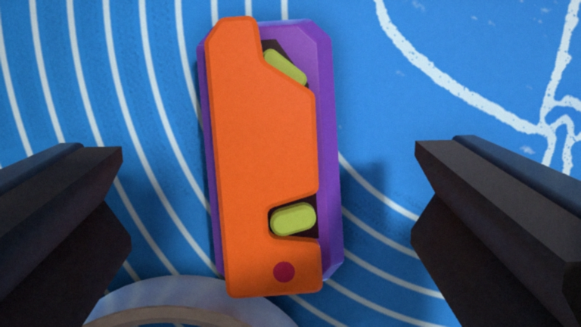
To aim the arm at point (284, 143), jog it 3 mm right and 7 mm up.
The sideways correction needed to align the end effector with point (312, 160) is 9 mm right.
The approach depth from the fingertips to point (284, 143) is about 12 mm.
